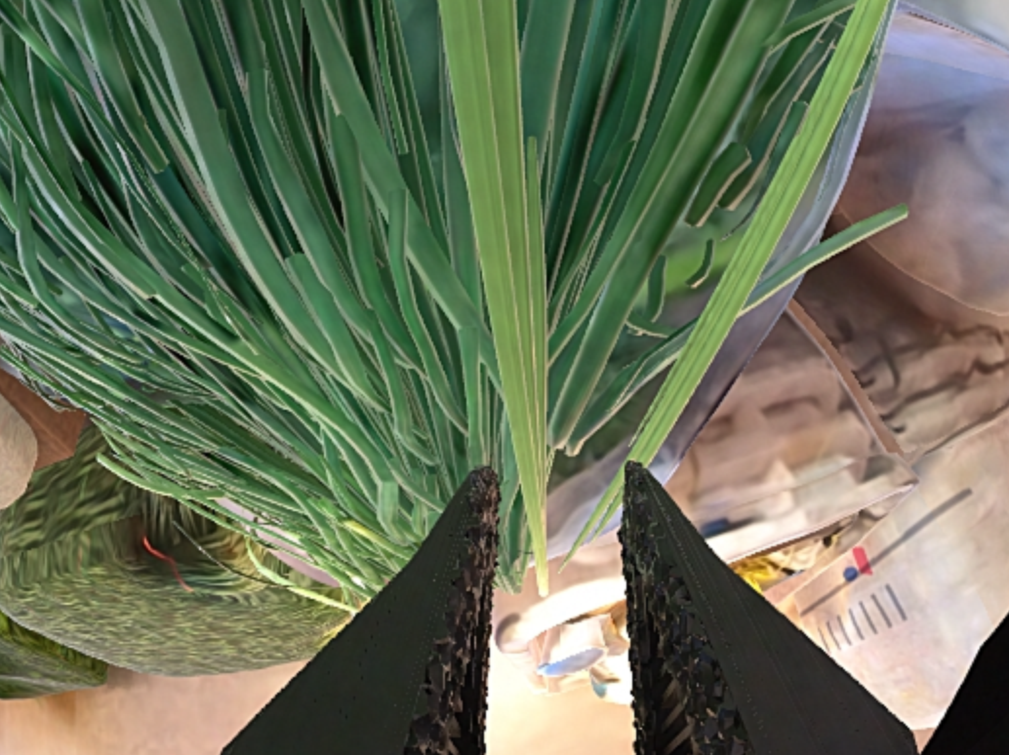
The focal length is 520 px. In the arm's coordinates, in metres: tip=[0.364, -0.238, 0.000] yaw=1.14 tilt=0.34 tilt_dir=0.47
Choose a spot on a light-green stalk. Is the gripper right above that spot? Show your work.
Light-green stalk: at (797, 178)
Where the gripper would land: (525, 385)
Gap right in the picture ≈ 0.061 m
Gap up in the picture ≈ 0.052 m
Picture right, in the arm's axes = (cos(yaw), sin(yaw)) = (cos(1.14), sin(1.14)) = (0.418, 0.909)
Picture up, in the arm's axes = (-sin(yaw), cos(yaw)) = (-0.909, 0.418)
Move = gap right * picture right + gap up * picture up = 0.061 * (0.418, 0.909) + 0.052 * (-0.909, 0.418) = (-0.022, 0.077) m
Goal = tip + move = (0.364, -0.238) + (-0.022, 0.077) = (0.342, -0.161) m
Distance to move = sqrt((-0.022)^2 + 0.077^2) = 0.080 m
Lined up (within 0.02 m)? 0.080 >= 0.02, so no
